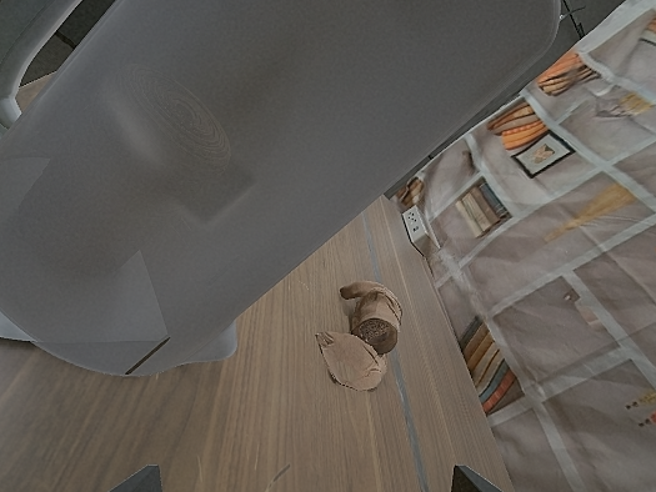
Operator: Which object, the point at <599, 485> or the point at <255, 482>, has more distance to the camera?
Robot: the point at <599, 485>
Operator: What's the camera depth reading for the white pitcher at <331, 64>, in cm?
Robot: 14.5 cm
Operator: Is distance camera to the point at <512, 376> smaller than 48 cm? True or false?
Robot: false
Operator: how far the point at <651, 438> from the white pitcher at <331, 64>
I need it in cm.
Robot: 64.6 cm
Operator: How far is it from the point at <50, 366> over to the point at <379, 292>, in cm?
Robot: 34.7 cm
